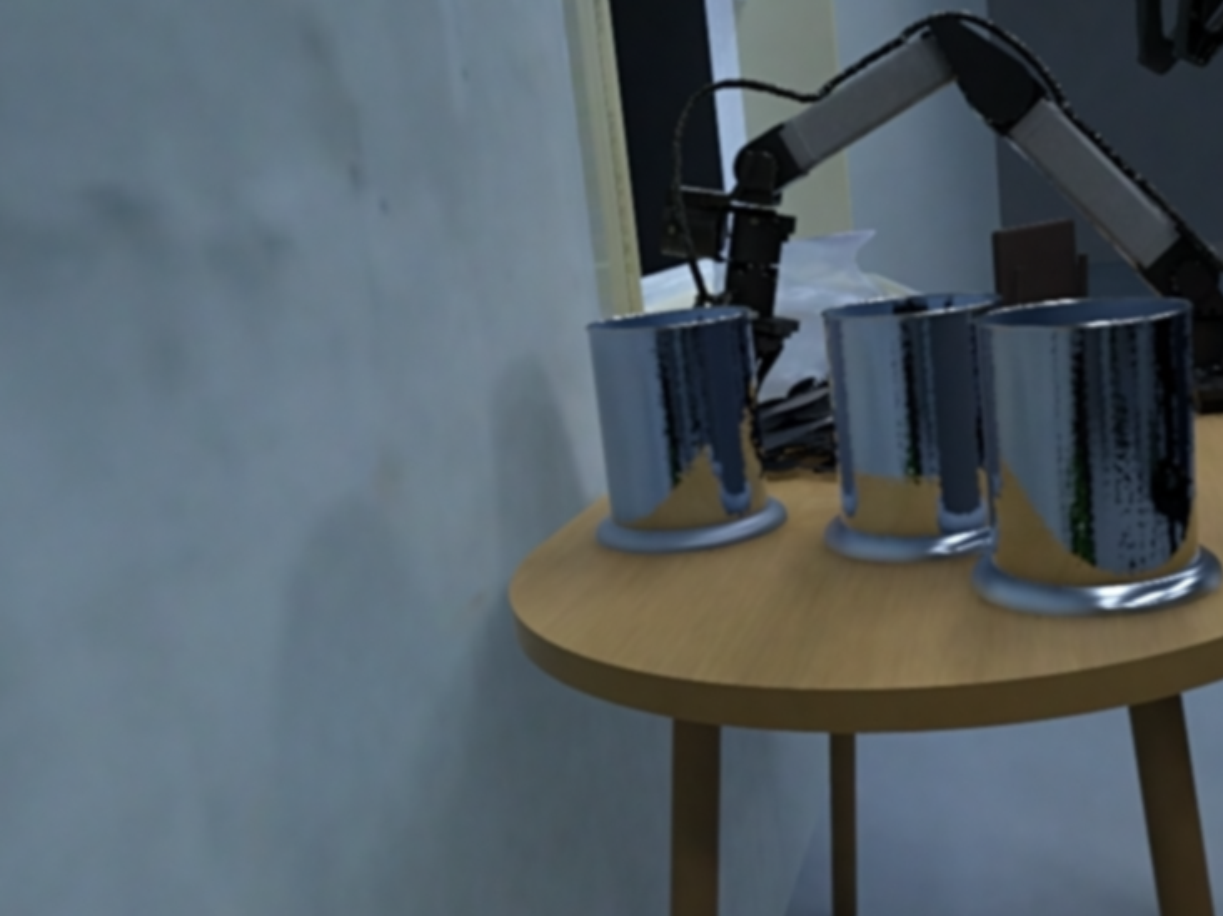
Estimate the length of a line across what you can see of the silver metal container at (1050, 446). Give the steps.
Physical size ~ 12.3 cm
Opposite edges: (984, 457), (1195, 457)
Apparent size = 1195 - 984 = 211 px
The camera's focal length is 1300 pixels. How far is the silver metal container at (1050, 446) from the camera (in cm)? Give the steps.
Depth = focal length * physical size / apparent size = 1300 * 12.3 / 211 = 75.8 cm
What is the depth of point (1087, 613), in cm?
74.6
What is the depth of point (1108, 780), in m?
2.113
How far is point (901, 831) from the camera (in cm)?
201.5
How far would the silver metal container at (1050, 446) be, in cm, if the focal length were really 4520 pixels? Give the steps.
Depth = focal length * physical size / apparent size = 4520 * 12.3 / 211 = 263.5 cm
